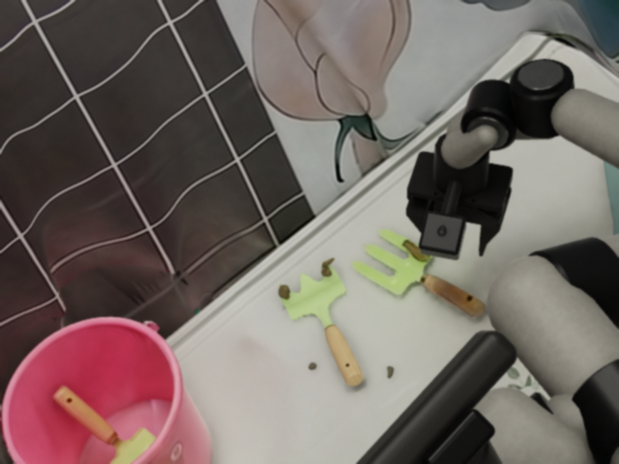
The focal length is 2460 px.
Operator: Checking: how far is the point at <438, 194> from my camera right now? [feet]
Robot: 8.4ft
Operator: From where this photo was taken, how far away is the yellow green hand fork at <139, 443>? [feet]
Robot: 8.9ft
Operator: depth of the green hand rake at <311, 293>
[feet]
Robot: 9.2ft
